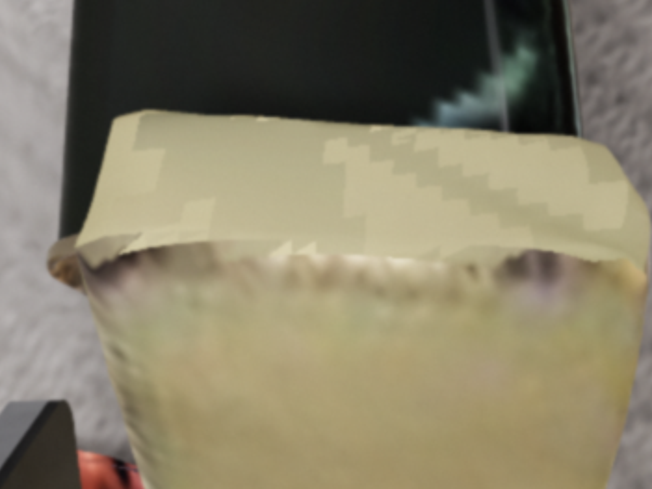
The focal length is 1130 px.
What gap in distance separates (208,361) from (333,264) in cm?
2.3

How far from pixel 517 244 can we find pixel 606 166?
0.071ft

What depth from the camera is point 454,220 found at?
13.8 centimetres

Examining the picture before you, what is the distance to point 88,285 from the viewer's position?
0.140 metres

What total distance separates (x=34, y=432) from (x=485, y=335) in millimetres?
56

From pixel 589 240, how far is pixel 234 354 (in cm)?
4.7

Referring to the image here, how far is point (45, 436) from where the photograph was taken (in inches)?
5.35

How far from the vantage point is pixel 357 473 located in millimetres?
161

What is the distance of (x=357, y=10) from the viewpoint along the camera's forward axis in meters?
0.180

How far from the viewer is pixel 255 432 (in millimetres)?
156

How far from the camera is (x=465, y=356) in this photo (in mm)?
144

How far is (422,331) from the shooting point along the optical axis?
142mm

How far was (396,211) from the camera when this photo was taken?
0.140m

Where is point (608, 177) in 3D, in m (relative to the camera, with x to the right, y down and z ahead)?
(0.036, -0.009, 0.145)

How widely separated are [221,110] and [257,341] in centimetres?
5.0

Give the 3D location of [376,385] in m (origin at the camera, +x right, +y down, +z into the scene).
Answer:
(0.007, 0.019, 0.149)

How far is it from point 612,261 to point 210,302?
0.049 m

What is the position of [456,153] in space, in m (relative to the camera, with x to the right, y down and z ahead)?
(0.017, -0.012, 0.149)
